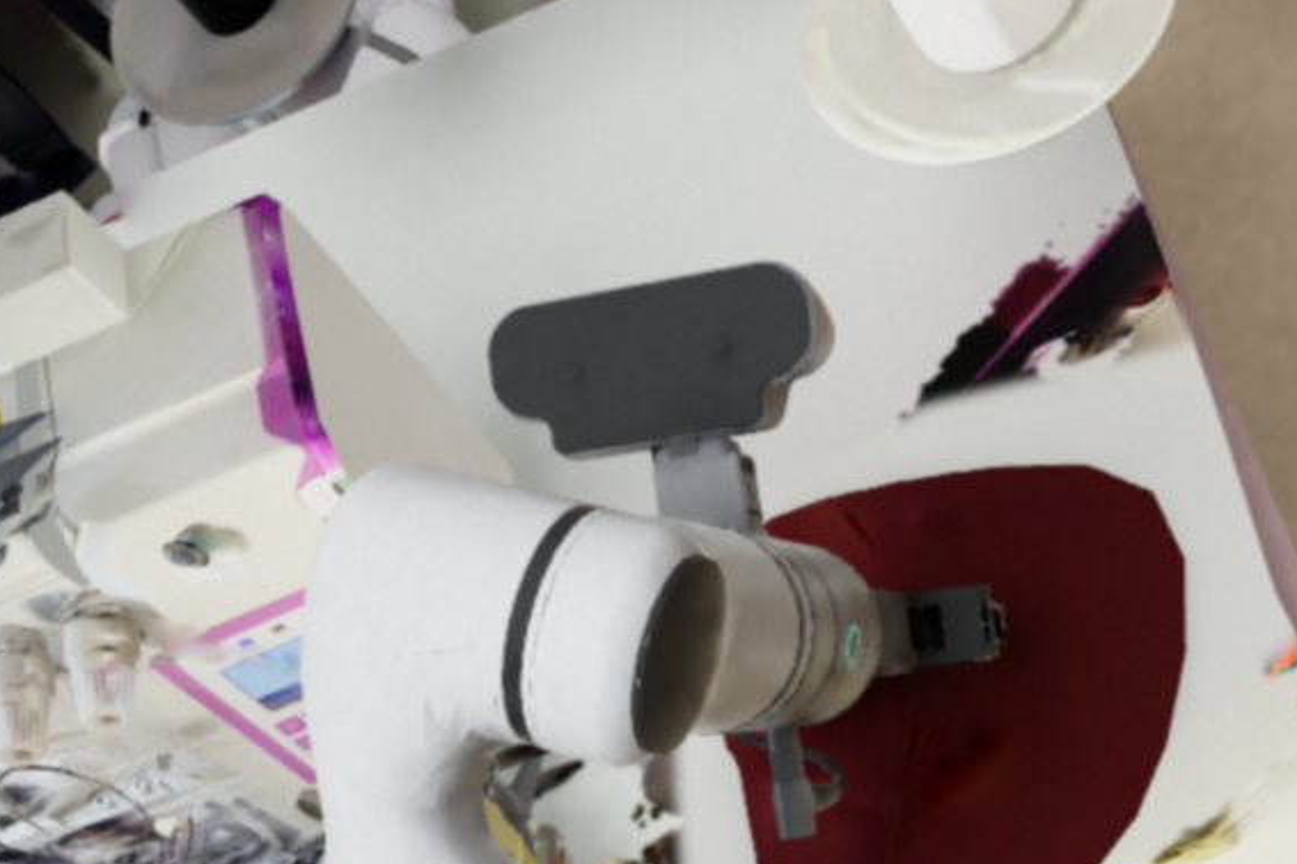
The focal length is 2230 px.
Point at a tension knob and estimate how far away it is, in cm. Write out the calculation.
Position in the image: (113, 670)
Endpoints: (103, 609), (103, 732)
Apparent span = 732 − 609 = 123 px
Actual span ≈ 4.0 cm
Distance from the camera = focal length × actual span ÷ apparent span = 2230 × 4.0 ÷ 123 = 72.5 cm
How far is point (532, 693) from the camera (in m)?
0.48
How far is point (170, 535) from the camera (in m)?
0.70
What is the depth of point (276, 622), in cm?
74.0
